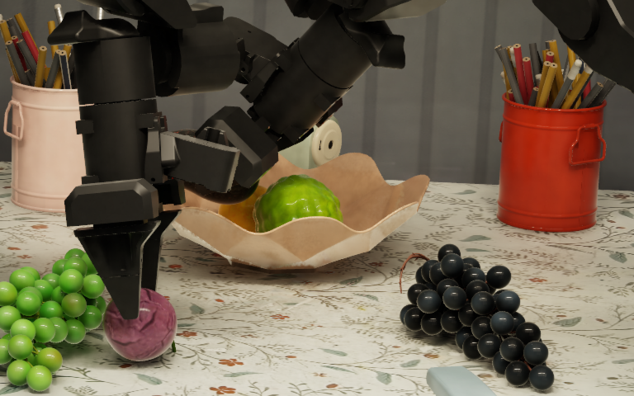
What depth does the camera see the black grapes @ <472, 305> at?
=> about 1.79 meters
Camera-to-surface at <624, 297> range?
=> about 1.98 meters
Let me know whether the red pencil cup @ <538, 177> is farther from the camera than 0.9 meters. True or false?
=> true
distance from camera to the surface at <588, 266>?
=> about 2.07 meters
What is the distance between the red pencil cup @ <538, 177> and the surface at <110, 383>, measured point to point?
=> about 0.59 meters
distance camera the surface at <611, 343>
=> about 1.86 meters
